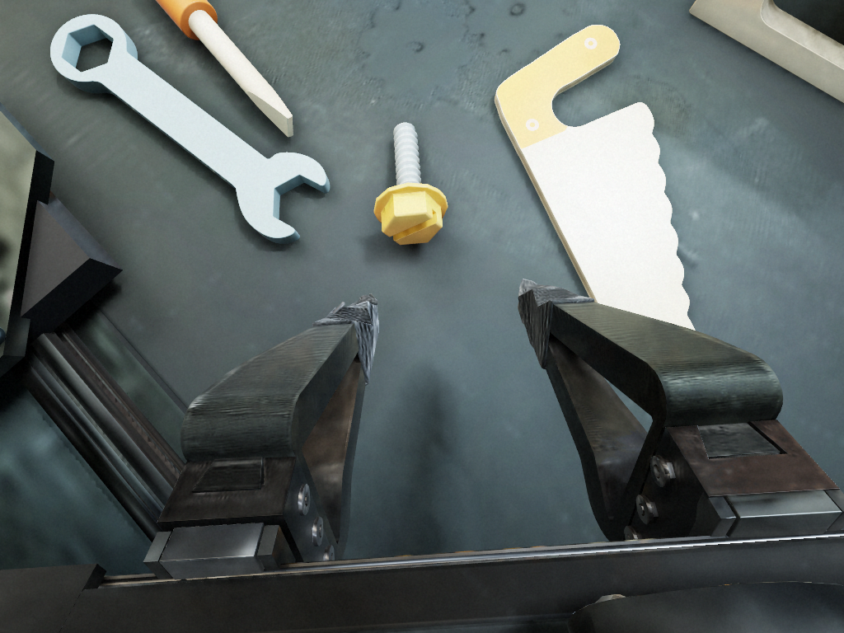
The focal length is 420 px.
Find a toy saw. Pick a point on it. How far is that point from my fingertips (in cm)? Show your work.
Where the fingertips would meet: at (445, 294), depth: about 14.9 cm
Toy saw: at (598, 200), depth: about 20.6 cm
Forward = object depth - fingertip depth = 20.6 - 14.9 = 5.7 cm
Right of the fingertips: about 7.9 cm
Down from the fingertips: about -4.9 cm
Total distance = sqrt(forward^2 + right^2 + down^2) = sqrt(5.7^2 + 7.9^2 + (-4.9)^2) = 10.9 cm
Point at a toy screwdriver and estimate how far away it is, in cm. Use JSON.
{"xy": [203, 29], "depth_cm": 20.7}
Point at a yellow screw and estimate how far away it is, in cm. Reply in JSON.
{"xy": [413, 202], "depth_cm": 18.0}
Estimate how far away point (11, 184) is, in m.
0.17
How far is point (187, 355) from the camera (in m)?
0.20
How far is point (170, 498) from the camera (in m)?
0.07
